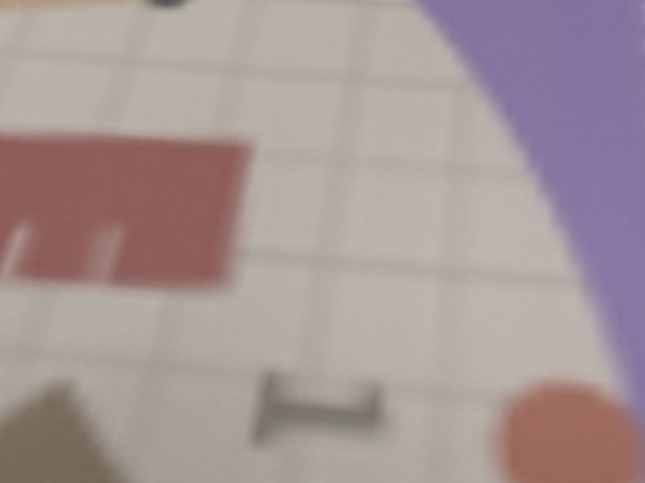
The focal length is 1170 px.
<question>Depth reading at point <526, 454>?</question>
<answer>Around 9.7 cm.</answer>
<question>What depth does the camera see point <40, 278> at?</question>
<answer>Around 11.0 cm.</answer>
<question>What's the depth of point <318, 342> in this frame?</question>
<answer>It's 10.4 cm away.</answer>
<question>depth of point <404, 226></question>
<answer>It's 11.2 cm away.</answer>
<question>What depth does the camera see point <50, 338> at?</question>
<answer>I'd say 10.6 cm.</answer>
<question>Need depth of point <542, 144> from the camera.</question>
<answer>Looks like 11.8 cm.</answer>
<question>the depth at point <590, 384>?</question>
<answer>Roughly 10.1 cm.</answer>
